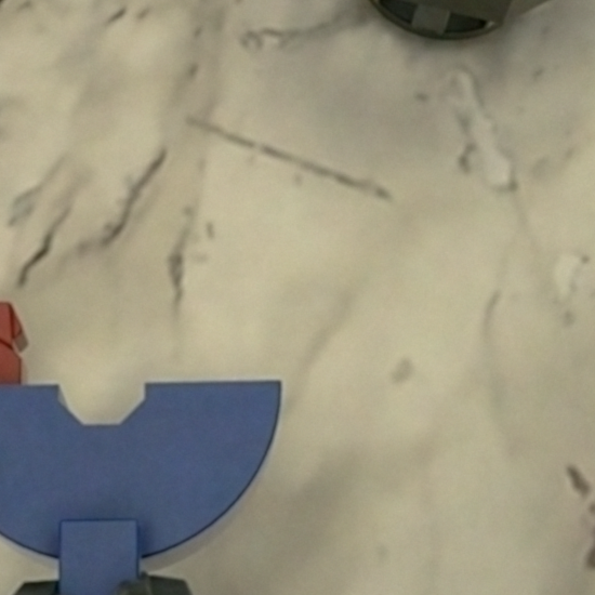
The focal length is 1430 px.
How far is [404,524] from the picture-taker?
0.650ft

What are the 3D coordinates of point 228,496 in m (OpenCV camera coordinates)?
(-0.007, 0.020, 0.146)

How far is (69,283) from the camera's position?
207mm

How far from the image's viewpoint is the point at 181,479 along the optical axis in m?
0.15

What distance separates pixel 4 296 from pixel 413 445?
63 millimetres

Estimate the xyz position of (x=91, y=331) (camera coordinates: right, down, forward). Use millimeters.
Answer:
(-30, 5, 205)

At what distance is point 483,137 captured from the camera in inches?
8.59

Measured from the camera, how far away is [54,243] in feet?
0.69

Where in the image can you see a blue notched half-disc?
(66,471)

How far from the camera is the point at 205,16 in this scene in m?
0.22

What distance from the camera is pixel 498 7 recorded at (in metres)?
0.19

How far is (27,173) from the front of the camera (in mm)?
212

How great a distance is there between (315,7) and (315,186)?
3.1cm
